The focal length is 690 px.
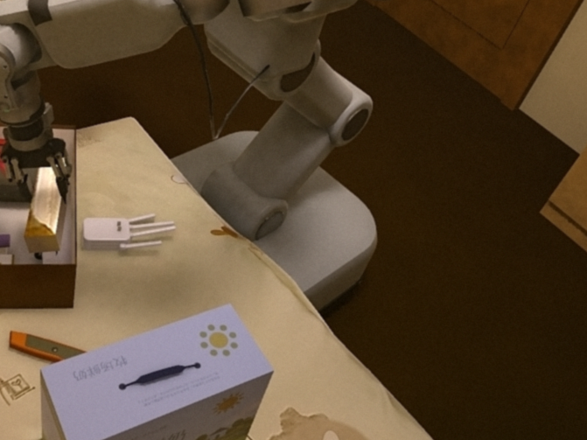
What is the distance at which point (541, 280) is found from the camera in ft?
7.75

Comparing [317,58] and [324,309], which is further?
[324,309]

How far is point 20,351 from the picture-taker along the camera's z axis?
1054 millimetres

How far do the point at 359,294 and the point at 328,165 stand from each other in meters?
0.58

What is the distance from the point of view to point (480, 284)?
227.0 cm

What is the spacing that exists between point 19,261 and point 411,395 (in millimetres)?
1141

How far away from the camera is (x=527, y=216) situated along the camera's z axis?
2595 millimetres

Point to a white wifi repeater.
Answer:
[99,232]

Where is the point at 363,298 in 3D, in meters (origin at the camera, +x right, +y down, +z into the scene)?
(0.208, 0.235, 2.090)

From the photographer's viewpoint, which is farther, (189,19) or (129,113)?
(129,113)

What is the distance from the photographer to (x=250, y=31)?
1.27 meters

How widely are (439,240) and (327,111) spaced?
913mm

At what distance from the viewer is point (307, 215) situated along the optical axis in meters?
1.89

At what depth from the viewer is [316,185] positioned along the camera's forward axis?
6.531 ft

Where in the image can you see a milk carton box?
(178,392)

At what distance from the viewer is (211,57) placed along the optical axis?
2.80 m

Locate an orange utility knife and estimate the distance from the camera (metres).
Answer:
[45, 353], 1.051 metres

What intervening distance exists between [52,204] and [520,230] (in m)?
1.90

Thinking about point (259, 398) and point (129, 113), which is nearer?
point (259, 398)

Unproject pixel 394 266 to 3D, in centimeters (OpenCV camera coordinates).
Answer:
(32.1, 14.7, 222.3)
